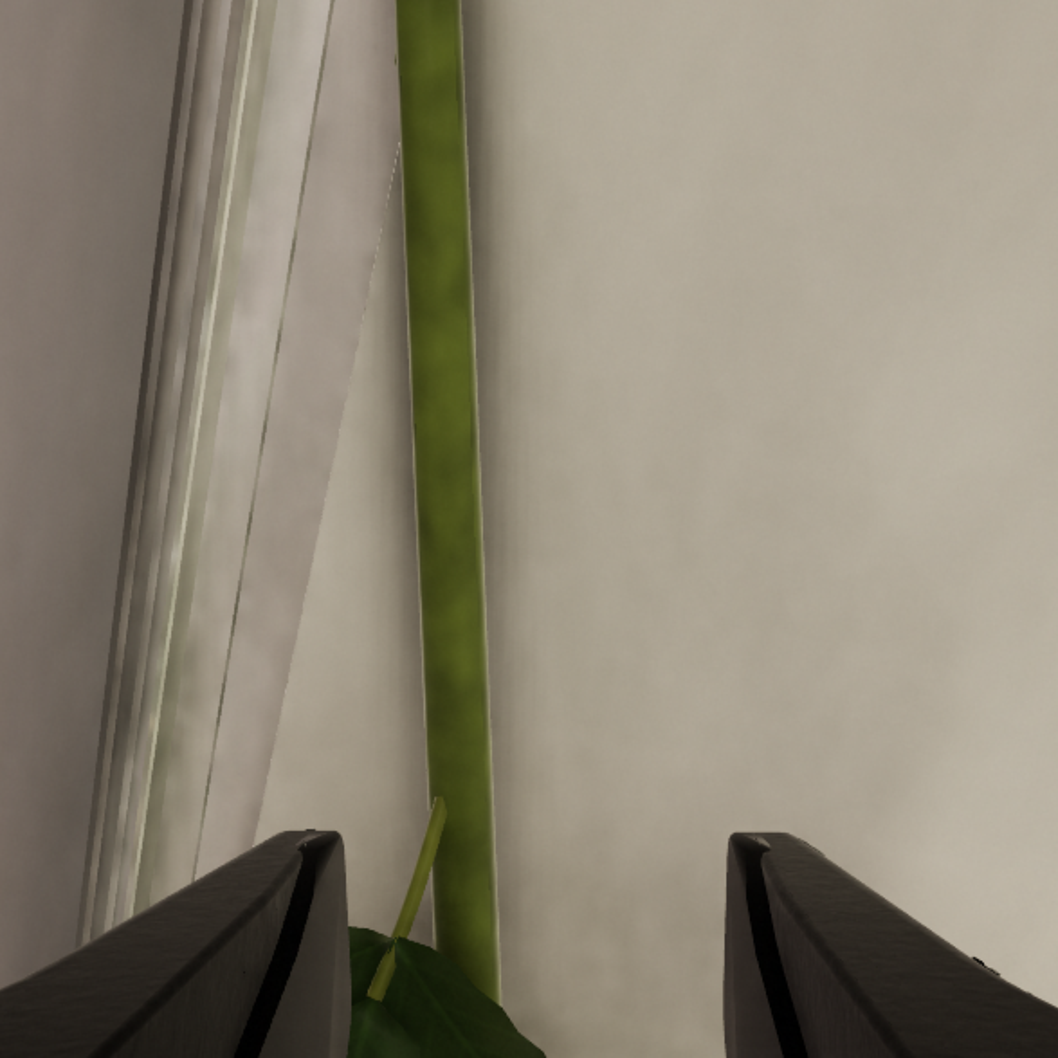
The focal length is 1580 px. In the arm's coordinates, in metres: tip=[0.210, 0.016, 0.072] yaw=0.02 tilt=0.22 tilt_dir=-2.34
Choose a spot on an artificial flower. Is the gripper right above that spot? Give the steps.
Artificial flower: pixel (411, 1021)
Where the gripper would land: (651, 462)
Offset right in the image ≈ -0.020 m
Offset up in the image ≈ -0.051 m
Image right, in the arm's axes = (cos(yaw), sin(yaw)) = (cos(0.02), sin(0.02)) = (1.000, 0.020)
Image up, in the arm's axes = (-sin(yaw), cos(yaw)) = (-0.020, 1.000)
Move = offset right · image right + offset up · image up = -0.020 · (1.000, 0.020) + (-0.051) · (-0.020, 1.000) = (-0.019, -0.051) m
New position = tip + move = (0.210, 0.016) + (-0.019, -0.051) = (0.191, -0.035) m
Distance to move = √((-0.019)² + (-0.051)²) = 0.054 m
Lined up (within 0.02 m)? 0.054 ≥ 0.02, so no
